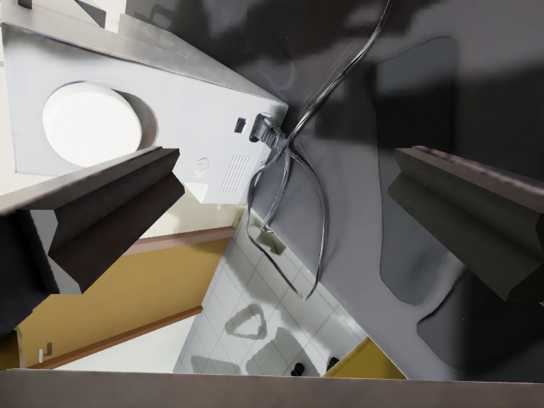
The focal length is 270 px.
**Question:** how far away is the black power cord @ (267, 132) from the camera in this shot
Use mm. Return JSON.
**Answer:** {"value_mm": 339}

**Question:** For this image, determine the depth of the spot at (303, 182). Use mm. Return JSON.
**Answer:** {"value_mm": 357}

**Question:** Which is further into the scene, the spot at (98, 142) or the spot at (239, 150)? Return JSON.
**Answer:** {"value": "spot at (239, 150)"}

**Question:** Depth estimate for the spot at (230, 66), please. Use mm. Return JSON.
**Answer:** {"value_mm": 455}

